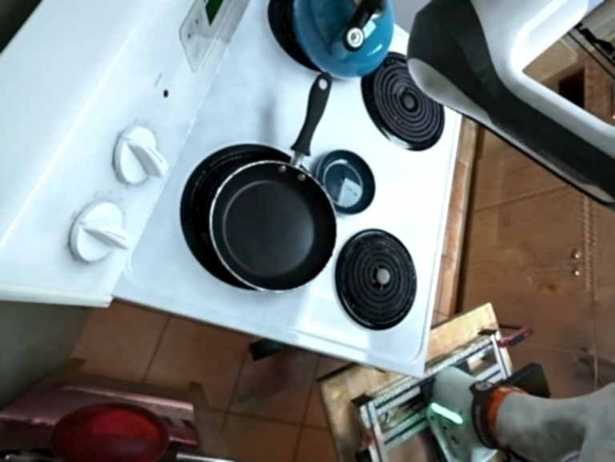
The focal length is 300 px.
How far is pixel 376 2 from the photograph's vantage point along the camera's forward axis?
0.453 meters

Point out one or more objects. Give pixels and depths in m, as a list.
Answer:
- dark teal dish (338, 174): 0.570 m
- black frying pan (273, 213): 0.492 m
- stove burner (408, 102): 0.676 m
- stove knob (139, 165): 0.260 m
- blue kettle (320, 35): 0.511 m

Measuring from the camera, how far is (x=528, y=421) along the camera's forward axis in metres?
0.543

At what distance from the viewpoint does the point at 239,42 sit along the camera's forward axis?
0.537 m

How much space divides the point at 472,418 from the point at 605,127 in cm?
64.2

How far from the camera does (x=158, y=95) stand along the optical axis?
27.6cm

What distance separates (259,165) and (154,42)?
231 millimetres

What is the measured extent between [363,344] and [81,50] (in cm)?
53.0

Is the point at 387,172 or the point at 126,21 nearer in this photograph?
the point at 126,21

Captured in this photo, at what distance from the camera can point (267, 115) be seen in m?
0.534

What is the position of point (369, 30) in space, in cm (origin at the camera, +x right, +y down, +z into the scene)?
(10.7, -34.5, 51.3)

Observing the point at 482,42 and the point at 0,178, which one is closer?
the point at 0,178

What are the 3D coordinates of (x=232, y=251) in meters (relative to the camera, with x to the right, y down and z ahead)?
(-0.115, 0.031, 0.455)

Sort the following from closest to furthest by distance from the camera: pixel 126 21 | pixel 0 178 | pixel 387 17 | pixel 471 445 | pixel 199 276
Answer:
pixel 0 178, pixel 126 21, pixel 199 276, pixel 387 17, pixel 471 445

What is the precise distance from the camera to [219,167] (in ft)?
1.608

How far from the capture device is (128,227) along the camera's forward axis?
29.0 cm

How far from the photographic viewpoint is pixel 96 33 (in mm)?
214

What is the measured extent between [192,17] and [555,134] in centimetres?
33.7
